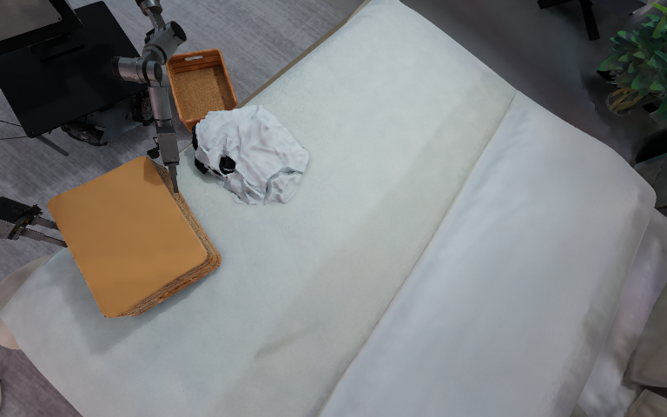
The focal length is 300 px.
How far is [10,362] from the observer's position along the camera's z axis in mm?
1174

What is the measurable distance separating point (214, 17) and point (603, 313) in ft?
7.751

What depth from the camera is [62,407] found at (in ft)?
3.805

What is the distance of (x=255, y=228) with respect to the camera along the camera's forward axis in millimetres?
988

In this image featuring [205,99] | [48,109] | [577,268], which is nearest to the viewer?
[577,268]

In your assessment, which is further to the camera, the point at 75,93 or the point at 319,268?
the point at 75,93

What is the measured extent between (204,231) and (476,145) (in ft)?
3.578

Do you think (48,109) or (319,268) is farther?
(48,109)

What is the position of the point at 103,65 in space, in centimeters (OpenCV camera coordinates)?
(-95.2, -59.2, 122.5)

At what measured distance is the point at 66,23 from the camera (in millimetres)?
942

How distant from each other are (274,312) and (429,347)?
1.627ft

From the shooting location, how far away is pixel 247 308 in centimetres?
91.6

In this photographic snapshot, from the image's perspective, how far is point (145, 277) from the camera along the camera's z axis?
76.7 cm

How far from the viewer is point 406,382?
2.894 feet

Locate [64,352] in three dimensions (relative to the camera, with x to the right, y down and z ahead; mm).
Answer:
(-776, 415, 853)

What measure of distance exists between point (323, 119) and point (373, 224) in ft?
1.481

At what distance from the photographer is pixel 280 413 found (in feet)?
2.817
